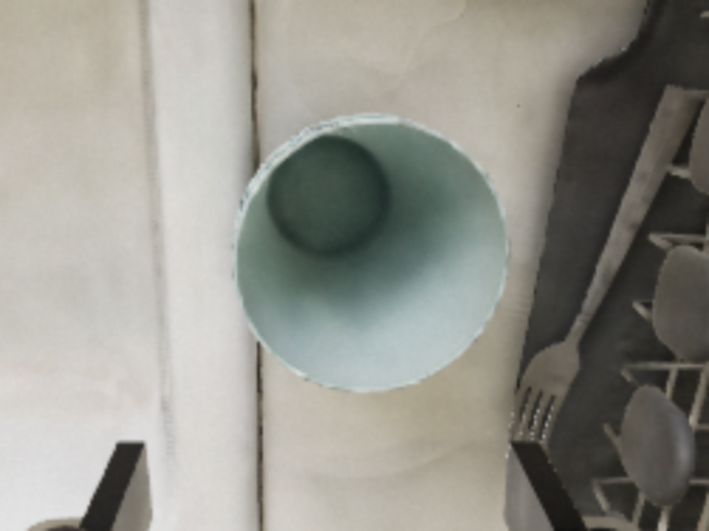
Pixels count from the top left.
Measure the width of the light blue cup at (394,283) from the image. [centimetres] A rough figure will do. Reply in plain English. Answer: I'd put it at 9 cm.
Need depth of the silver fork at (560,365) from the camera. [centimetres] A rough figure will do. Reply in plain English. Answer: That's 40 cm.
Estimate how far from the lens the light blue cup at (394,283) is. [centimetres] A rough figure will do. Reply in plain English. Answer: Depth: 33 cm.
